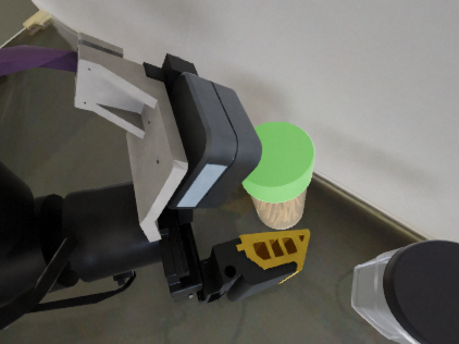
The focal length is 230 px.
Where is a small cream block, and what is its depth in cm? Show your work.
Location: (37, 22)
Edges: (28, 29), (49, 13)
Size in pixels = √((49 - 28)² + (29 - 13)²) = 26 px
Actual size ≈ 5.5 cm
Distance from the camera = focal length · actual size / size in pixels = 230 · 5.5 / 26 = 48.7 cm
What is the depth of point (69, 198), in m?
0.13
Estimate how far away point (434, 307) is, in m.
0.10
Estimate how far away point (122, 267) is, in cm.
13.4
